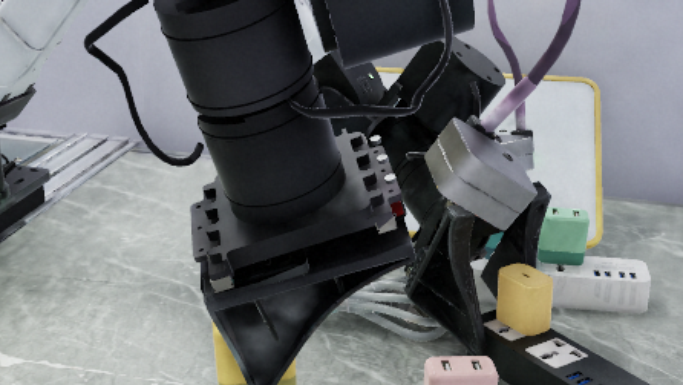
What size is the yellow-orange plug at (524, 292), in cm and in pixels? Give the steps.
Real size ≈ 5.4 cm
Edges: (521, 334), (527, 265)
Size in pixels = √((527 − 521)² + (334 − 265)²) = 69 px
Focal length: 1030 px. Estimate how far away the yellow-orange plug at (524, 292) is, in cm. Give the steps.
Depth = focal length × real size ÷ size in pixels = 1030 × 5.4 ÷ 69 = 80.6 cm
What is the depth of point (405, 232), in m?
0.476
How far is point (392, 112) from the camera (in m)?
0.426
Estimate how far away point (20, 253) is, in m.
1.003
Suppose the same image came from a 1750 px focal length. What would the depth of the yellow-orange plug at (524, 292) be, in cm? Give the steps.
Depth = focal length × real size ÷ size in pixels = 1750 × 5.4 ÷ 69 = 137.0 cm
